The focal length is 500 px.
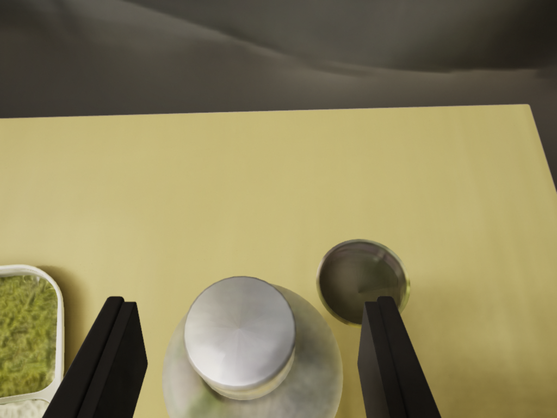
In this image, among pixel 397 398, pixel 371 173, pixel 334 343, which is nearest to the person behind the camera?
pixel 397 398

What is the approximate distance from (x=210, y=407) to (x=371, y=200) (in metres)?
0.242

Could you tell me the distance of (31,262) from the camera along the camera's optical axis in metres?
0.345

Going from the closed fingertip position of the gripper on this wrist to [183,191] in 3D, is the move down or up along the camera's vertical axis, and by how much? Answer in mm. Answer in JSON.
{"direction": "up", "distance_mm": 45}

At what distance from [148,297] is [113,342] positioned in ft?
0.754

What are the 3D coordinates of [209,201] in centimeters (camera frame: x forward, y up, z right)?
(36.5, 0.5, -5.1)

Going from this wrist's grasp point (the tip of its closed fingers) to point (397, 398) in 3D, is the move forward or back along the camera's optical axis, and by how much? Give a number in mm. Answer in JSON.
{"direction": "back", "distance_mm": 31}

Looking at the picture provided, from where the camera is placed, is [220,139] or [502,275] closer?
[502,275]

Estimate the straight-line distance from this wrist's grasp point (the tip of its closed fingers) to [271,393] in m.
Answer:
0.028

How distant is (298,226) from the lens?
13.97 inches

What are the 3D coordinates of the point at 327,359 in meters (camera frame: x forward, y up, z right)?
(0.163, -0.049, 0.016)

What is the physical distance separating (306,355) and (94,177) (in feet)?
0.897

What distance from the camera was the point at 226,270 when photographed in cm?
34.0

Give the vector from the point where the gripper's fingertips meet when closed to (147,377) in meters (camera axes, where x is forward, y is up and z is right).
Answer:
(0.181, -0.072, -0.074)

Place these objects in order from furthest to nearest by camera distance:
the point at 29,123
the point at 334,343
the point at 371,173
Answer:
the point at 29,123
the point at 371,173
the point at 334,343

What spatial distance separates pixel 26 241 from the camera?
352 millimetres

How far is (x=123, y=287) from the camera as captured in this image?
13.21 inches

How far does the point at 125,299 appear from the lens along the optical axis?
1.089 ft

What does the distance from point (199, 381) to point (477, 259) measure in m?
0.250

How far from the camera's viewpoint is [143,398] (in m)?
0.303

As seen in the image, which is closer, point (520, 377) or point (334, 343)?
point (334, 343)

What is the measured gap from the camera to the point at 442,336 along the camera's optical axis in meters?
0.319

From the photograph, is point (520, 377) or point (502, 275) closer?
point (520, 377)

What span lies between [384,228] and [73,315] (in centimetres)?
21.8

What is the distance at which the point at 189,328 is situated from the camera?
12.6cm

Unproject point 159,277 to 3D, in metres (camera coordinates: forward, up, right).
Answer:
(0.338, -0.047, -0.081)

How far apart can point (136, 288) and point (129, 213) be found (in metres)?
0.058
